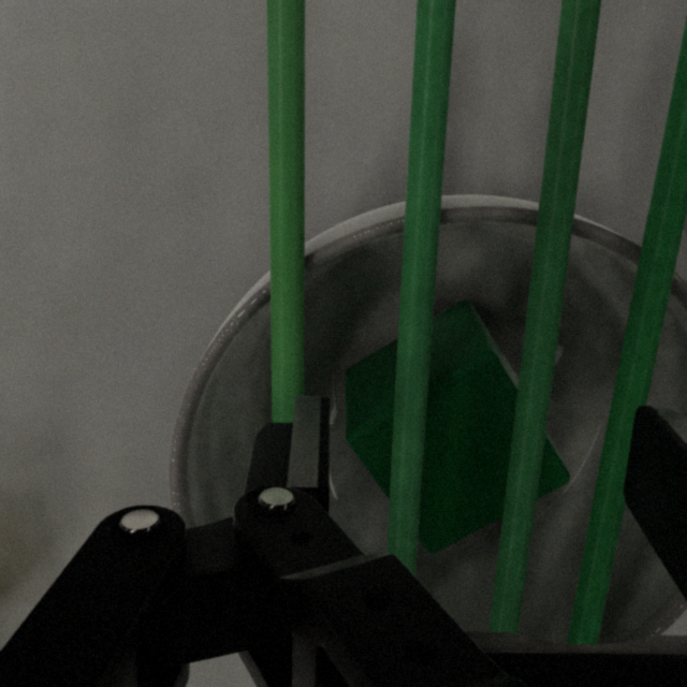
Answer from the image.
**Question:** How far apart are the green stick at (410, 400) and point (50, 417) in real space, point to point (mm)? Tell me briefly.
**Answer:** The Euclidean distance from the green stick at (410, 400) to point (50, 417) measures 160 millimetres.

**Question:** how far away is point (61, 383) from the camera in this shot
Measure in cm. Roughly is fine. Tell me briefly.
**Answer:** In this image, the depth of point (61, 383) is roughly 29 centimetres.

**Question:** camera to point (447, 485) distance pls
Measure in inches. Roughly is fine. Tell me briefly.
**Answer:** Point (447, 485) has a depth from the camera of 9 inches.

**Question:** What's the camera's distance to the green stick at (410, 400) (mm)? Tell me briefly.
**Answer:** The green stick at (410, 400) has a depth from the camera of 198 millimetres.

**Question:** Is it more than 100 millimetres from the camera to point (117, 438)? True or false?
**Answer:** true

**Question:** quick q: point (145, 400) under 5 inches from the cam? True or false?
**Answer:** false

